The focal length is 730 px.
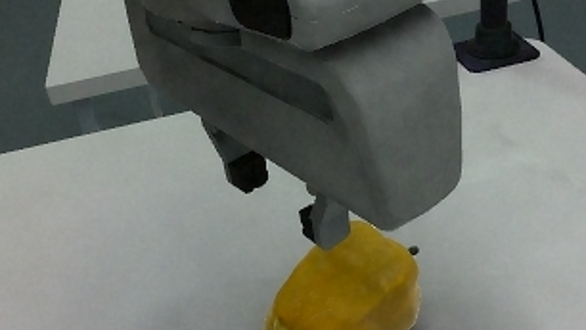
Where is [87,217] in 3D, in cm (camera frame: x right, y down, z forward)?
(-17.8, 4.5, 62.2)

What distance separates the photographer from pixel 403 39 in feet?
0.807

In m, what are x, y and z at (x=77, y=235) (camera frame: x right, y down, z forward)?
(-0.181, 0.058, 0.603)

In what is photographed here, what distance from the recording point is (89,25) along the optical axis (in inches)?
39.58

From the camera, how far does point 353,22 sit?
228 millimetres

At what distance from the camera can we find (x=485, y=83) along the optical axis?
28.26 inches

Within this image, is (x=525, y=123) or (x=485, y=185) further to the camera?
(x=525, y=123)

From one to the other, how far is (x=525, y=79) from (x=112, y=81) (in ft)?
1.541

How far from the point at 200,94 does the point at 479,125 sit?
376 millimetres

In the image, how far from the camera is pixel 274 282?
0.524 meters

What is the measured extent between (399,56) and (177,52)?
0.138m

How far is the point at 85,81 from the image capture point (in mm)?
862

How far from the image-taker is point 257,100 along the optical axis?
0.301m

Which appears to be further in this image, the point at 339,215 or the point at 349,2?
the point at 339,215

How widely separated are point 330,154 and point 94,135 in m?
0.517

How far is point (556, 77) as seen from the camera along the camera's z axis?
70.8 cm

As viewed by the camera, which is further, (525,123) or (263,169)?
(525,123)
